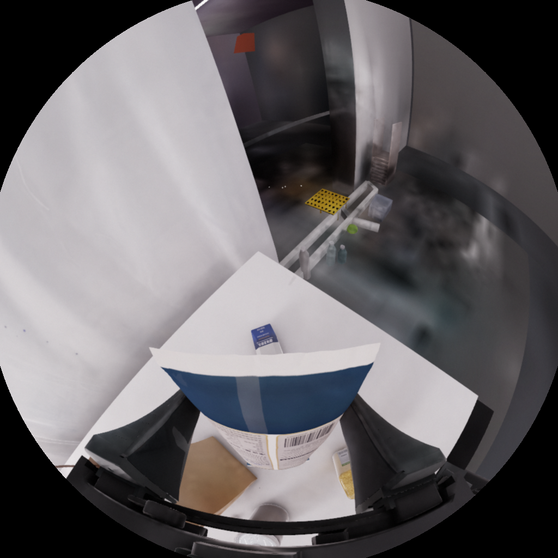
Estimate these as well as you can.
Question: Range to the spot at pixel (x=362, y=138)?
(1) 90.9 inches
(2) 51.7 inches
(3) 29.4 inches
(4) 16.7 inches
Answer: 2

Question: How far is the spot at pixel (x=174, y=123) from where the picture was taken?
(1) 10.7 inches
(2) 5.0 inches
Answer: 1

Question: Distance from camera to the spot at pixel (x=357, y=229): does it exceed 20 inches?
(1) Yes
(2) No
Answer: 1

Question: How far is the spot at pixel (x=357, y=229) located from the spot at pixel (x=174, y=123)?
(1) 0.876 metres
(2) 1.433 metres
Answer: 2

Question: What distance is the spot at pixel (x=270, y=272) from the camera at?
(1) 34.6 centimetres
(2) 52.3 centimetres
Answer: 2

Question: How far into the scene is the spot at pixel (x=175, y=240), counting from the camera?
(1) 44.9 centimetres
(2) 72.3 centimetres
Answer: 1

